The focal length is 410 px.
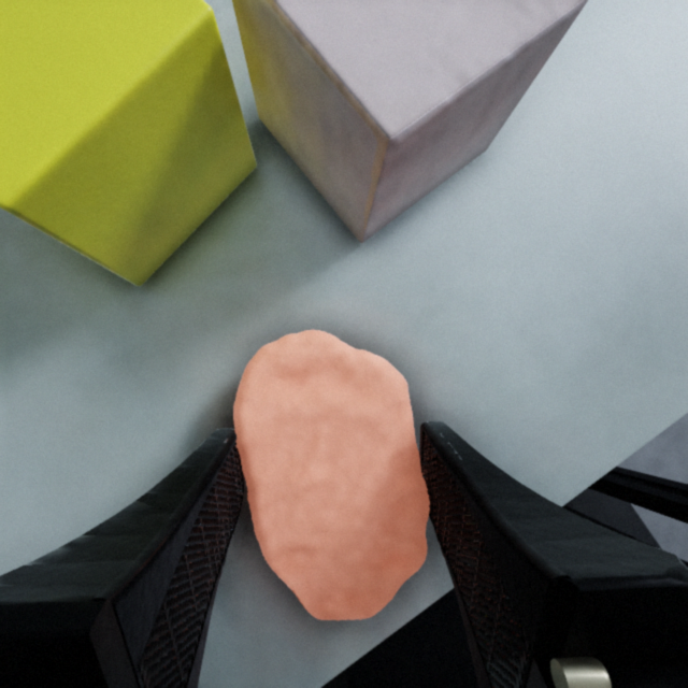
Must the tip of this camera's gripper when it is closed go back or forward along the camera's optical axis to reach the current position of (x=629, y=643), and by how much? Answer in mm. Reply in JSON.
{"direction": "back", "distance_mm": 67}

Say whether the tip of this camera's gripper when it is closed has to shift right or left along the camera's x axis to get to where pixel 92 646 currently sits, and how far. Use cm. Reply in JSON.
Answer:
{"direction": "left", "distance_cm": 2.7}

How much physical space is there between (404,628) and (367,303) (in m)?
0.591

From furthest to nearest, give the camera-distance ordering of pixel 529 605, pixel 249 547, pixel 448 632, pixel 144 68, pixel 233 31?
pixel 448 632 → pixel 233 31 → pixel 249 547 → pixel 144 68 → pixel 529 605

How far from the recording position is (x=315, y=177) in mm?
137

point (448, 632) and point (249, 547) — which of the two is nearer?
point (249, 547)

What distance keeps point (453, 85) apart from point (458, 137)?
0.029 m

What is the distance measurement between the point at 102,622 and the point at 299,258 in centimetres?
11.2

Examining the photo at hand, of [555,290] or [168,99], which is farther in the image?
[555,290]

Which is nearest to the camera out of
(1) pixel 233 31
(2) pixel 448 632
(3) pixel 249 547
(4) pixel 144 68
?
(4) pixel 144 68

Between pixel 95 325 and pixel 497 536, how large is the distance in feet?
0.436

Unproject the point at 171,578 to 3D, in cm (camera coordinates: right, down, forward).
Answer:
(-3.1, 4.2, 7.2)

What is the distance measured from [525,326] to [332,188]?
8.1 cm

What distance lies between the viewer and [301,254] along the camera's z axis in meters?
0.142

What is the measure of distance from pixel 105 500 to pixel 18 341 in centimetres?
5.9

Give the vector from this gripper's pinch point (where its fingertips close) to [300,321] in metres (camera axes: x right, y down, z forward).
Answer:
(-0.011, -0.040, 0.015)

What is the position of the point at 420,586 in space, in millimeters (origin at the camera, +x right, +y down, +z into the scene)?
(25, 78, 131)

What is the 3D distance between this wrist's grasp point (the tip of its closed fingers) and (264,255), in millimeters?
70

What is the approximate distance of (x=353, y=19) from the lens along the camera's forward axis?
0.086 m

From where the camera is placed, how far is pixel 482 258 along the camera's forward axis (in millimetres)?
145

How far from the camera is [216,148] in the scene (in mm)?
118

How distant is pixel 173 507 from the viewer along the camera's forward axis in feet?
0.266

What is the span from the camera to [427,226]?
146 millimetres

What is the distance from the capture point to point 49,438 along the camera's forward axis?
0.130 meters

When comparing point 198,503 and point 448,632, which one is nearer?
point 198,503

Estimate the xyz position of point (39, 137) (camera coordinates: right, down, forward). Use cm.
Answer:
(-5.9, -4.0, 7.9)

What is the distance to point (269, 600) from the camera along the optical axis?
0.420 feet
